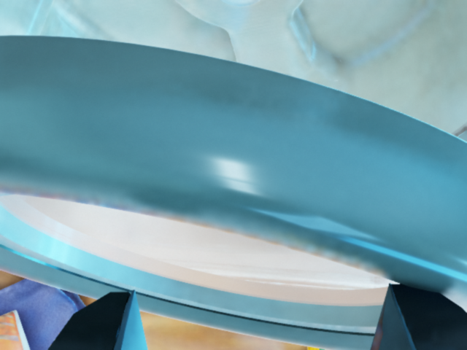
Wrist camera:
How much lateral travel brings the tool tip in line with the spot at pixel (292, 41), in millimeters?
Right by 30 millimeters
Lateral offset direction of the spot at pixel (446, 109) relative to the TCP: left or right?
Right
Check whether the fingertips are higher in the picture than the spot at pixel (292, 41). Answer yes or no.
No
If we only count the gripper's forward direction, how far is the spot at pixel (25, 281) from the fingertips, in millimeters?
About 188 millimeters
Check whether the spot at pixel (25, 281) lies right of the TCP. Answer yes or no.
No
